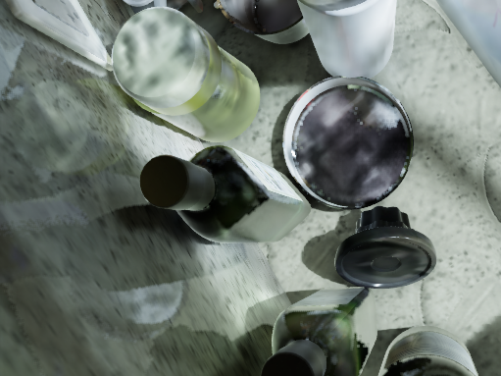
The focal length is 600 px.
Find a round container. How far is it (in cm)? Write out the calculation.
Pixel: (345, 150)
Edge pixels: (348, 77), (348, 210)
Apparent size = 210 − 77 = 133 px
Physical size ≈ 12.7 cm
Depth = focal length × physical size ÷ apparent size = 600 × 12.7 ÷ 133 = 57.3 cm
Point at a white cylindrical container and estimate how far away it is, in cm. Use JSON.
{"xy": [341, 27], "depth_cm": 41.4}
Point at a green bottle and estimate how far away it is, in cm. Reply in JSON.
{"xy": [329, 346], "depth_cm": 37.3}
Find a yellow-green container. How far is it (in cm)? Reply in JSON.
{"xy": [174, 81], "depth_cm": 43.0}
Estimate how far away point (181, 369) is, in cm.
32.3
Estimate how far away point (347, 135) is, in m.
0.588
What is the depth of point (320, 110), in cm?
59.3
